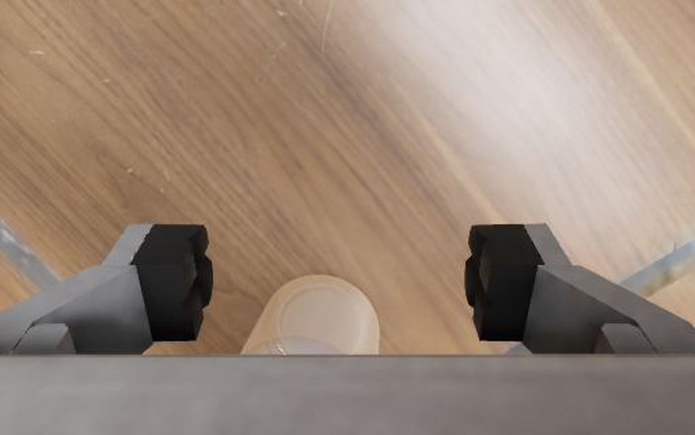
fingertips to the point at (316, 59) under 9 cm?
no

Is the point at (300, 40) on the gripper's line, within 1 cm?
no

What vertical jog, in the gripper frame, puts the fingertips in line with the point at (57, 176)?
8.1 cm down

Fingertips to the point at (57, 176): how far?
~28.2 cm

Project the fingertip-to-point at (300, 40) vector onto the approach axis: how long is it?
~21.5 cm

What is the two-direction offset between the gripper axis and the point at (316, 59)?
1.5 cm to the left / 1.2 cm down

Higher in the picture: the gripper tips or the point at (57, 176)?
the point at (57, 176)

